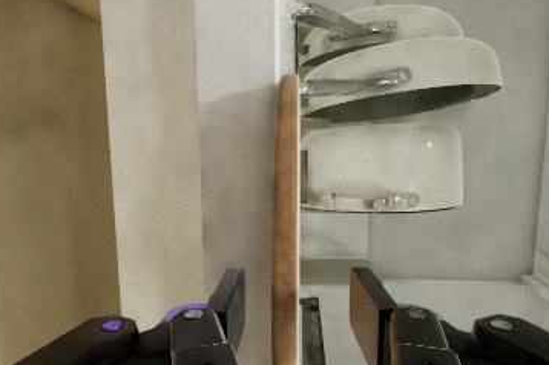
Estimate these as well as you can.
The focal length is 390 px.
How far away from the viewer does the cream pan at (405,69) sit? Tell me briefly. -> That's 0.476 m.
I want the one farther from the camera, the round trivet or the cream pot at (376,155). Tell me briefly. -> The cream pot is more distant.
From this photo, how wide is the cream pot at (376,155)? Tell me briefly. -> I'd say 0.124 m.
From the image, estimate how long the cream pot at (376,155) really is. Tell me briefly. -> About 0.220 m, I think.
